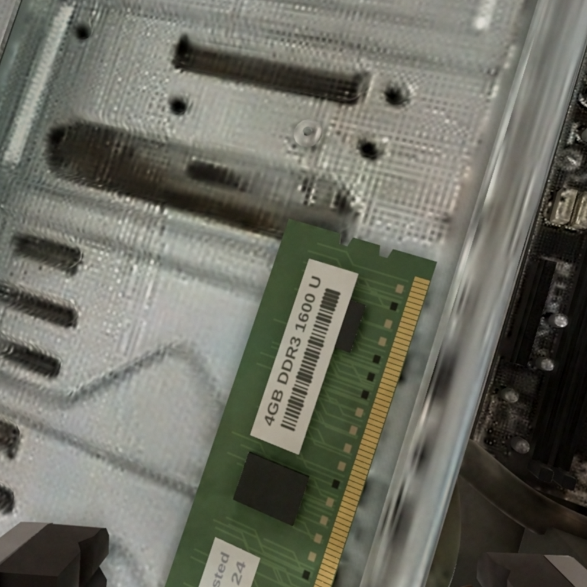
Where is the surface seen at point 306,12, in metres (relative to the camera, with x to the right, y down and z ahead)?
(0.003, -0.060, 0.094)

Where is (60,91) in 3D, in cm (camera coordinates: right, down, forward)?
(-5.6, -4.9, 10.5)

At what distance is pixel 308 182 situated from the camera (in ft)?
0.309

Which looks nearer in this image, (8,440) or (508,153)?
(508,153)

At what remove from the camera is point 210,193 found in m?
0.098

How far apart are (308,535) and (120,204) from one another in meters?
0.080

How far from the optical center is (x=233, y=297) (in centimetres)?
9.3

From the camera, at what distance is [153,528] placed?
0.298 feet

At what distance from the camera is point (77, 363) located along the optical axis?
9.8 centimetres

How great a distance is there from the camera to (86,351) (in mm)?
98

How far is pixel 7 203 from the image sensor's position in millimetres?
104

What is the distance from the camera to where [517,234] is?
7.6cm

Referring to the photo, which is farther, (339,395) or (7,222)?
(7,222)

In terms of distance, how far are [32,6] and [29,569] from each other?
122mm

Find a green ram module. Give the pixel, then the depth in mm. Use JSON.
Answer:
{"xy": [257, 495], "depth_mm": 84}

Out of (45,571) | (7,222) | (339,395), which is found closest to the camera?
(45,571)

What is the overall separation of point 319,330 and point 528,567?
5.1cm

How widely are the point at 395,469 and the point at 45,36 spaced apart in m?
0.125
